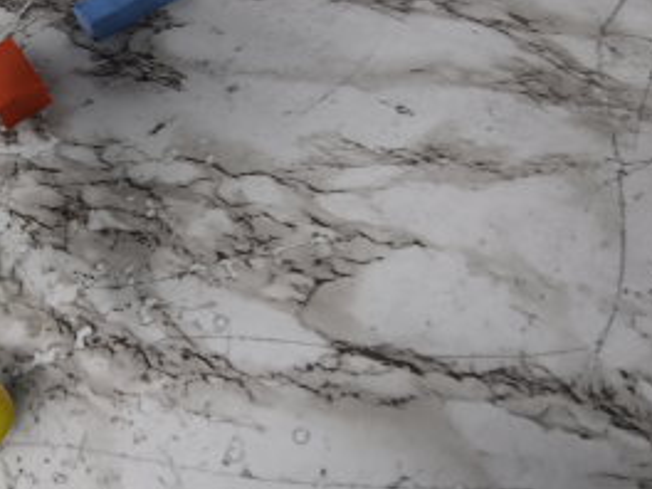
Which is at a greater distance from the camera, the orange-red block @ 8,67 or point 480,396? The orange-red block @ 8,67
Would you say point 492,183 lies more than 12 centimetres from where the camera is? Yes
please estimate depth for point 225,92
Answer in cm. 32.2 centimetres
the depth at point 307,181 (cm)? 28.2 centimetres
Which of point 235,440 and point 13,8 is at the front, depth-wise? Point 235,440
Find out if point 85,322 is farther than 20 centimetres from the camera Yes
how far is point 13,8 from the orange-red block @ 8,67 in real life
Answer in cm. 9.6 centimetres
